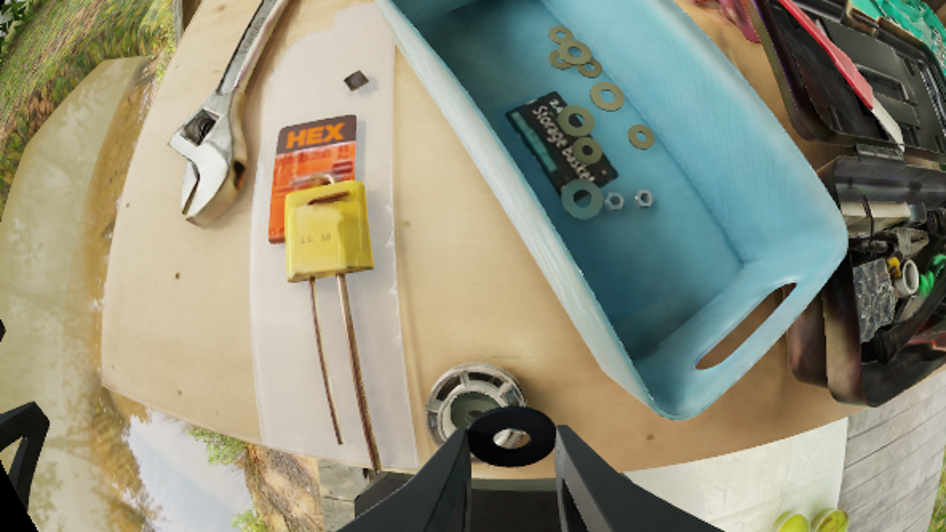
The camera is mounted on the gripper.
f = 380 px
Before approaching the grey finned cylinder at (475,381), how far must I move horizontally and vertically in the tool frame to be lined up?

Left 0.6 inches, then down 1.3 inches

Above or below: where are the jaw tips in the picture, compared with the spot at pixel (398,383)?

Below

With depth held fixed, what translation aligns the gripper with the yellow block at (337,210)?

Left 3.4 inches, then up 1.9 inches

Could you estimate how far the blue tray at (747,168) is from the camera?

Roughly 6.8 inches

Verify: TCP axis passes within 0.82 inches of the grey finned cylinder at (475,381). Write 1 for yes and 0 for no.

0

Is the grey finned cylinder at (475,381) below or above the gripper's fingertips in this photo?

Above

